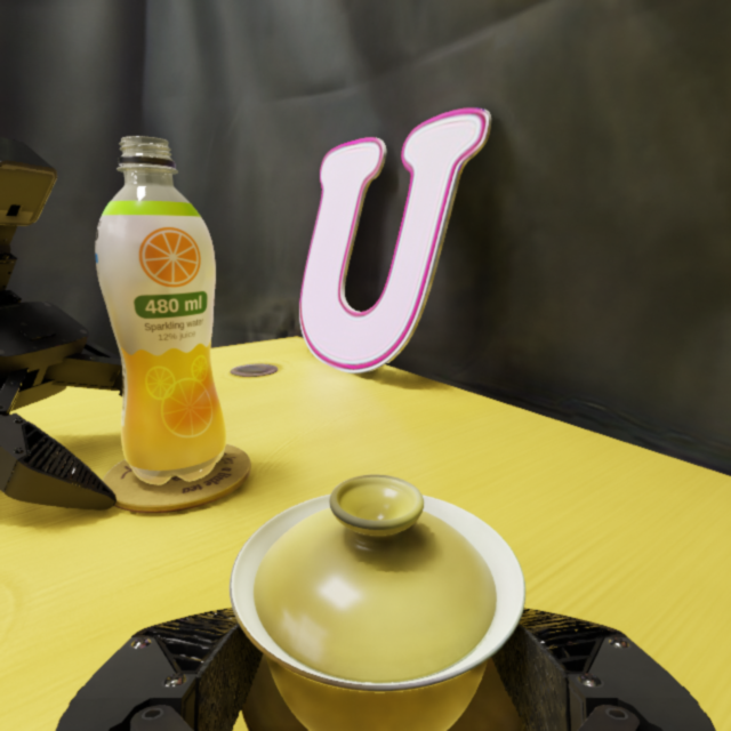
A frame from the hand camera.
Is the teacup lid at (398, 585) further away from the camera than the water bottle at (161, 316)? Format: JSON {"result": false}
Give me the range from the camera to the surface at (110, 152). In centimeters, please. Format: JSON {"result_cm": 82.2}
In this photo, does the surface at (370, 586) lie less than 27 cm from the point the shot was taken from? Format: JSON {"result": true}
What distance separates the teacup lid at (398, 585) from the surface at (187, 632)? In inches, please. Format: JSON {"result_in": 2.3}
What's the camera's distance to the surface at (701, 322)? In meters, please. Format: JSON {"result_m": 0.384}
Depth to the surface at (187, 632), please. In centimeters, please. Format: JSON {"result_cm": 13.7}
